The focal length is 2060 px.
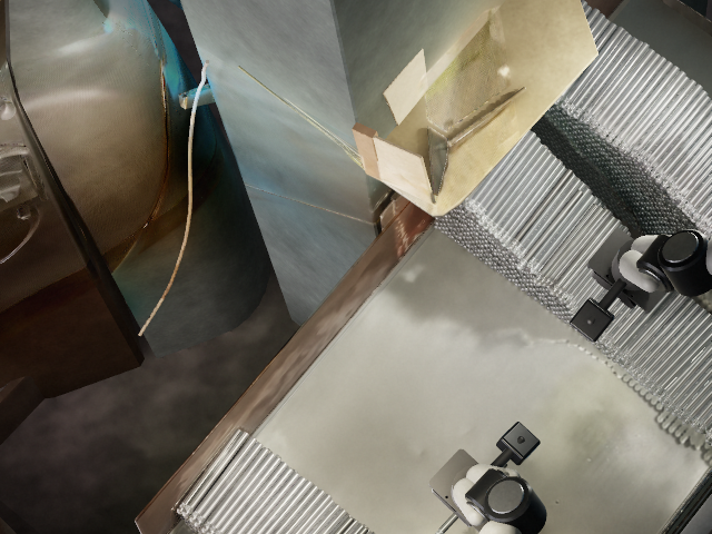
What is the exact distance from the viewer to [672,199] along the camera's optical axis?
9.273 ft

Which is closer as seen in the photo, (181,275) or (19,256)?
(19,256)

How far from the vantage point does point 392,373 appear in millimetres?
2953

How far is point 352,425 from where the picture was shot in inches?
115.38

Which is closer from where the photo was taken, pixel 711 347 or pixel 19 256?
pixel 711 347

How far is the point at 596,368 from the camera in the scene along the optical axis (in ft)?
9.630

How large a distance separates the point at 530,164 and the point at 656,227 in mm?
219

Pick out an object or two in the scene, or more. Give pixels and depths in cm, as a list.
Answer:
- metallic rod [256, 512]: 278.5 cm

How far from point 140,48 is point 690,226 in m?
0.819

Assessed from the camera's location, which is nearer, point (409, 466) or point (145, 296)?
point (409, 466)

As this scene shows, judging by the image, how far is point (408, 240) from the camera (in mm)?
2960

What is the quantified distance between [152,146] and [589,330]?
84.2 cm

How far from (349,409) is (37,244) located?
642 mm

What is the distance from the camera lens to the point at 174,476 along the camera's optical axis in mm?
2742

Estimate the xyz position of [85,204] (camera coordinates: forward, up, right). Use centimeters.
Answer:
(320.5, 9.8, -42.2)

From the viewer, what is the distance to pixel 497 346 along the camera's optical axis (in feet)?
9.709

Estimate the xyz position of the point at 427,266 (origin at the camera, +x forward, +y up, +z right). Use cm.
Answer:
(300.2, 0.1, 10.5)

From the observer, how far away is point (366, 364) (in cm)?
295.8
